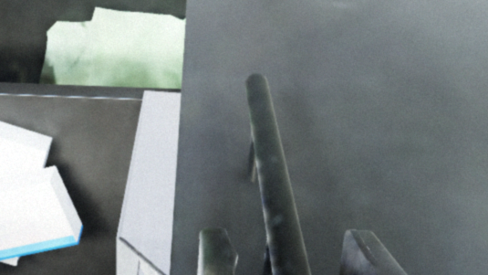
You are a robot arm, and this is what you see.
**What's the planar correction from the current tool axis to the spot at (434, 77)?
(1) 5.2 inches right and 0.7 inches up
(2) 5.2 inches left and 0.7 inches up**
(1)

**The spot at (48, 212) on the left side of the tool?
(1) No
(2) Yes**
(2)

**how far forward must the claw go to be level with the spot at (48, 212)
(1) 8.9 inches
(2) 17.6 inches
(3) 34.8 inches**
(1)

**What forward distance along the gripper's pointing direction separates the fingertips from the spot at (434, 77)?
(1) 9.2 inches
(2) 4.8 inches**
(1)

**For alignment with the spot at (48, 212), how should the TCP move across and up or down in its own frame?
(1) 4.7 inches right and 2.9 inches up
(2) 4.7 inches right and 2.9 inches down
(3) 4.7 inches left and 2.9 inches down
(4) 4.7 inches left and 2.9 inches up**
(3)

